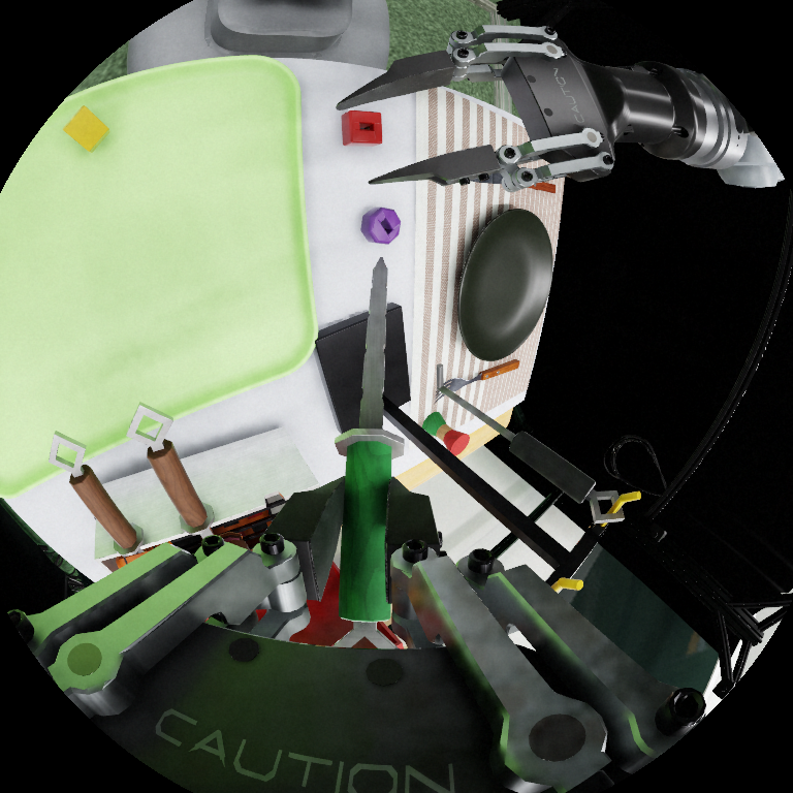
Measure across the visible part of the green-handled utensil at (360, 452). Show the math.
Physical size ≈ 2.8 cm
Edge pixels: (337, 452), (403, 453)
Apparent size = √((403 − 337)² + (453 − 452)²) = 66 px
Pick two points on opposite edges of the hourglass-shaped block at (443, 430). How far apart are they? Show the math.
Physical size ≈ 6.7 cm
Edge pixels: (426, 417), (465, 447)
Apparent size = √((465 − 426)² + (447 − 417)²) = 49 px
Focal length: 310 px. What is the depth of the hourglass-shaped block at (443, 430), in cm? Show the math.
Depth = focal length × physical size ÷ apparent size = 310 × 6.7 ÷ 49 = 42.4 cm
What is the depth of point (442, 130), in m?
0.22
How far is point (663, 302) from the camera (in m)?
0.80
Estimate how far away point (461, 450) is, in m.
0.40
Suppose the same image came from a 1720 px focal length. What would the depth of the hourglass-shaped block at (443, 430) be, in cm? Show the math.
Depth = focal length × physical size ÷ apparent size = 1720 × 6.7 ÷ 49 = 235.2 cm
